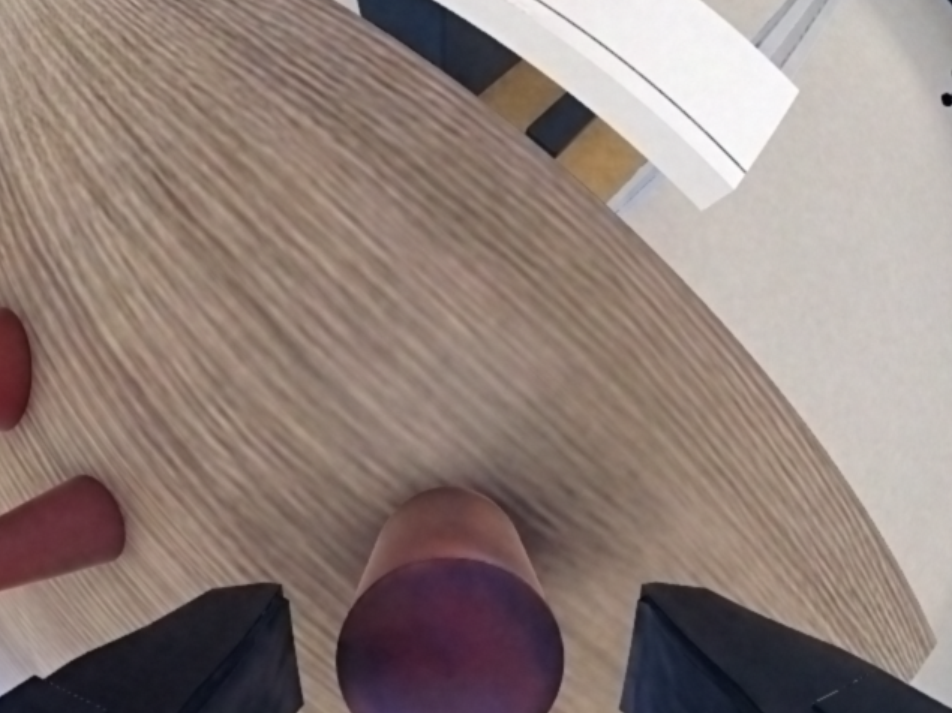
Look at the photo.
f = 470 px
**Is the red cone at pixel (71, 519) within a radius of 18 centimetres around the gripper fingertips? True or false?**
true

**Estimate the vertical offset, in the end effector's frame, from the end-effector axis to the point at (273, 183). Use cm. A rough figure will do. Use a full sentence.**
The TCP, moving up or down in the tool frame to center on the point at (273, 183), needs to go 9 centimetres up.

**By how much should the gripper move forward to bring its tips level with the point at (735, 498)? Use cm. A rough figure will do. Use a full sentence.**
The remaining forward travel before the fingers are even with the point at (735, 498) is 4 centimetres.

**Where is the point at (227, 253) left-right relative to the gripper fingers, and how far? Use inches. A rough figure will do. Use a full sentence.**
I need to move sideways to line up with the point at (227, 253), and the move is 2 inches left.

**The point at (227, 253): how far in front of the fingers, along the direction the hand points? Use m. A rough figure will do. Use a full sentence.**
Looking down the gripper's axis, the fingertips are behind the point at (227, 253) by 0.03 metres.

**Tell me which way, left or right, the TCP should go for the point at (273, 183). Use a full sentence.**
Relative to my fingers, the point at (273, 183) is on my left.

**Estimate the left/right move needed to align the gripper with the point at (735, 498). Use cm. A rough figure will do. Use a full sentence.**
Lining my fingers up with the point at (735, 498) takes a sideways move of 7 centimetres right.

